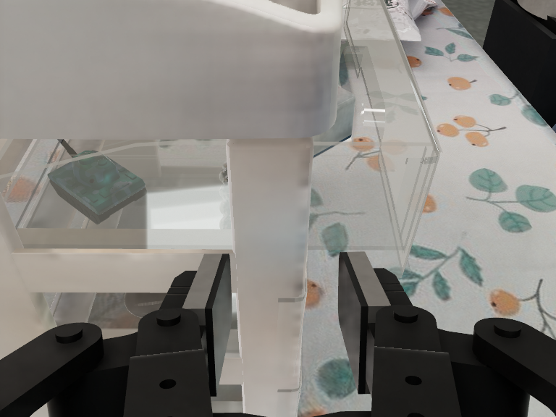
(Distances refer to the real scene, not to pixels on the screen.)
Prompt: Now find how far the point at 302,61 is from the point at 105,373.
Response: 3.3 inches.

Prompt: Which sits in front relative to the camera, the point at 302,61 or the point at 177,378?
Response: The point at 177,378.

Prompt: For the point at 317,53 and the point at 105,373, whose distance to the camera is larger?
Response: The point at 317,53.

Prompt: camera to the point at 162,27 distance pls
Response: 5.1 inches.

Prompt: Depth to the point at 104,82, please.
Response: 5.5 inches.

